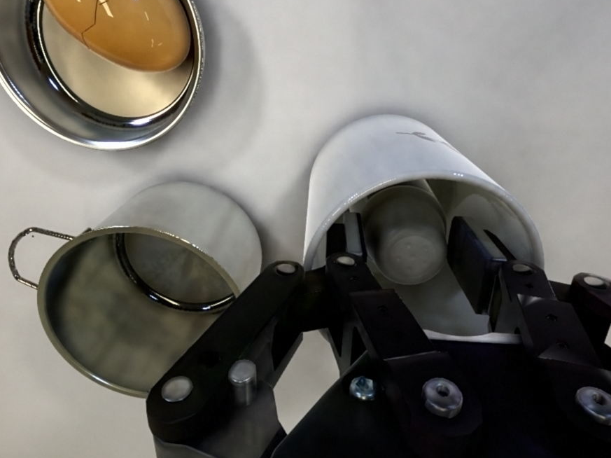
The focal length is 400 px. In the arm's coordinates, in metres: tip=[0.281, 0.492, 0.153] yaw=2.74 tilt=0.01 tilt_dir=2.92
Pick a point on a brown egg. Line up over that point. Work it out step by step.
Brown egg: at (144, 13)
Where the gripper would land: (383, 188)
Offset right in the picture: about -0.107 m
Offset up in the picture: about 0.083 m
Picture right, in the arm's axes = (cos(yaw), sin(yaw)) = (cos(2.74), sin(2.74)) = (-0.920, 0.391)
Picture up, in the arm's axes = (-sin(yaw), cos(yaw)) = (-0.391, -0.920)
Move = offset right * picture right + offset up * picture up = -0.107 * (-0.920, 0.391) + 0.083 * (-0.391, -0.920) = (0.066, -0.118) m
New position = tip + move = (0.281, 0.492) + (0.066, -0.118) = (0.347, 0.374) m
Distance to move = sqrt(0.066^2 + (-0.118)^2) = 0.135 m
Already lined up (within 0.02 m)? 0.135 >= 0.02, so no
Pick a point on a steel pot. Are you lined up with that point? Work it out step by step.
Steel pot: at (154, 246)
Where the gripper would land: (383, 188)
Offset right in the picture: about -0.134 m
Offset up in the picture: about -0.045 m
Picture right, in the arm's axes = (cos(yaw), sin(yaw)) = (cos(2.74), sin(2.74)) = (-0.920, 0.391)
Picture up, in the arm's axes = (-sin(yaw), cos(yaw)) = (-0.391, -0.920)
Move = offset right * picture right + offset up * picture up = -0.134 * (-0.920, 0.391) + (-0.045) * (-0.391, -0.920) = (0.141, -0.011) m
New position = tip + move = (0.281, 0.492) + (0.141, -0.011) = (0.422, 0.481) m
Distance to move = sqrt(0.141^2 + (-0.011)^2) = 0.141 m
Lined up (within 0.02 m)? 0.141 >= 0.02, so no
